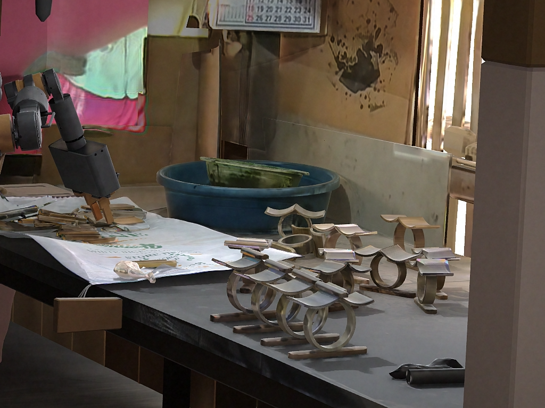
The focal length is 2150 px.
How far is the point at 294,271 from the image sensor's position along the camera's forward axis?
3.257 m

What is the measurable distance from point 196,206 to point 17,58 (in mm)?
703

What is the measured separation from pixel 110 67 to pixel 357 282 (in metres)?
1.410

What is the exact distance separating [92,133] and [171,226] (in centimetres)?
73.3

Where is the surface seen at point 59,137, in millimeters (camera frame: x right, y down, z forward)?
(-479, -150, 4839)

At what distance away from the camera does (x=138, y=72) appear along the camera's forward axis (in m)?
4.901

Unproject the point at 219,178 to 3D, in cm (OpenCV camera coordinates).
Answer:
(-10.6, -5.1, 431.6)

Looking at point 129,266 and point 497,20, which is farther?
point 129,266

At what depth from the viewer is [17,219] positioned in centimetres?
418.6

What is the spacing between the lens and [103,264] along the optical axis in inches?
148.36

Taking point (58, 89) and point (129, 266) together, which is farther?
point (58, 89)

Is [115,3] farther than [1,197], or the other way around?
[115,3]

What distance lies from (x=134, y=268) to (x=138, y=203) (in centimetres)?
95.9

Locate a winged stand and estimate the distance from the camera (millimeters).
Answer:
[430,286], 3522 millimeters

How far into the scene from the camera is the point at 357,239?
3769 mm

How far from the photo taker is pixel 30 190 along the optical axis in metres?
4.364

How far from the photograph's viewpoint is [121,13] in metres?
4.904

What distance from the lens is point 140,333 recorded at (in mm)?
3637
